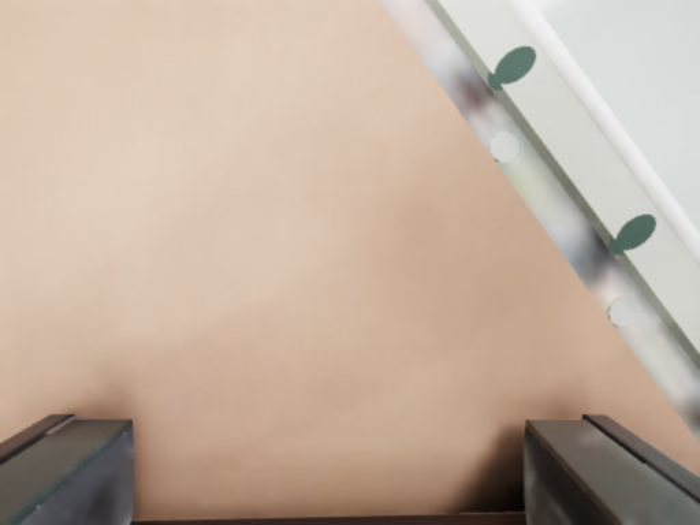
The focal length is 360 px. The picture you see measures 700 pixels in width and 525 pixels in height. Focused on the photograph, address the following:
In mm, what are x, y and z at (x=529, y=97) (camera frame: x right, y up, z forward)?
(32, 29, 63)

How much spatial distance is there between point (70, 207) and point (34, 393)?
0.034m

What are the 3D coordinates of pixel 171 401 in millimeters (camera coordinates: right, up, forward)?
(-32, -25, 65)

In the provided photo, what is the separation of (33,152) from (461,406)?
88mm

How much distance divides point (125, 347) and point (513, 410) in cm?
7.2

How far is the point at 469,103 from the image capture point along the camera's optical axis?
0.218 ft

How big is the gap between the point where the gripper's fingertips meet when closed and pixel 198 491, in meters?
0.026

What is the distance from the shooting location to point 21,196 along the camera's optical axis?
6.2cm

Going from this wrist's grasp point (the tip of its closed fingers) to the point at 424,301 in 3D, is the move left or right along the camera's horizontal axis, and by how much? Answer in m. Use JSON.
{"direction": "right", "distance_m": 0.018}

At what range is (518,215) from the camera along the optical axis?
65mm

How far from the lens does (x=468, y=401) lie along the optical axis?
0.220ft

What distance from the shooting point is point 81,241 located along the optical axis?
0.063 metres

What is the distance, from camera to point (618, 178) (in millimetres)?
65

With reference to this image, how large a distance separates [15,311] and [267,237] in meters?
0.046

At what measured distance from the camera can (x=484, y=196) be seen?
65mm

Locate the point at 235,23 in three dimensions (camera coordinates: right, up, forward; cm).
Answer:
(-2.0, 4.1, 6.2)

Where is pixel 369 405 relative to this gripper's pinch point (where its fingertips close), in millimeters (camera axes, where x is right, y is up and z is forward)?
(8, 10, -8)

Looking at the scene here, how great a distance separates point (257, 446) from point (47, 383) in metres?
0.039

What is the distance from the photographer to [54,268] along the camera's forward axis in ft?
0.208

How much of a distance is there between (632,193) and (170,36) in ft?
0.282

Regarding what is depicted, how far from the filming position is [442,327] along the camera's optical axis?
0.066 m
